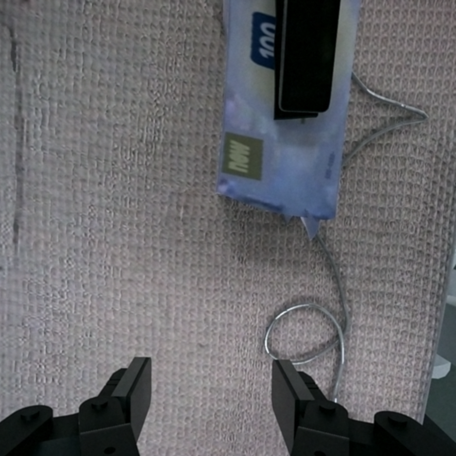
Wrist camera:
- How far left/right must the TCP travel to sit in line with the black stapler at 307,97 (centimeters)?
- Right 5 centimeters.
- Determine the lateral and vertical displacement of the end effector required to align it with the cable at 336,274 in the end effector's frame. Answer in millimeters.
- Right 121 millimeters / up 20 millimeters.
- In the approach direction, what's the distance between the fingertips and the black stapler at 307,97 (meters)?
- 0.05 meters.
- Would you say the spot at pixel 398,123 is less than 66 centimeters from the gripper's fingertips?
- Yep.
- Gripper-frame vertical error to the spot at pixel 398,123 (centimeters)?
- Up 16 centimeters.
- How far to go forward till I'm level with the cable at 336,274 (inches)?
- 7 inches.
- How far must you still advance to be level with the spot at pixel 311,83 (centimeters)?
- 5 centimeters.
